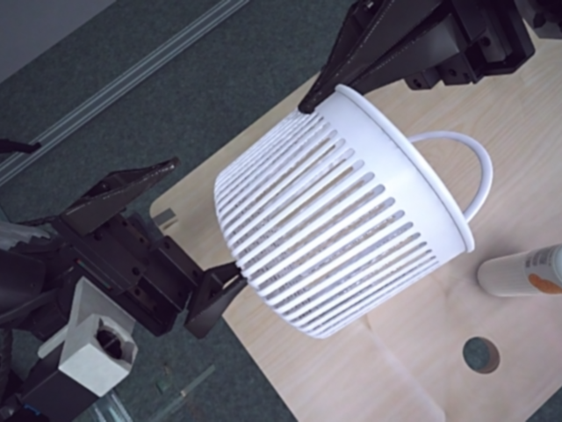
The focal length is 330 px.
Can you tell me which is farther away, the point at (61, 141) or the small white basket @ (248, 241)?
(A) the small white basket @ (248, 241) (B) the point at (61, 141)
(B) the point at (61, 141)
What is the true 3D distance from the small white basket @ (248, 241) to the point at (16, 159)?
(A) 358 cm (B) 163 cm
(B) 163 cm
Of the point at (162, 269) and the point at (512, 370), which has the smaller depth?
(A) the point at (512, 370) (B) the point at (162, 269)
(B) the point at (162, 269)
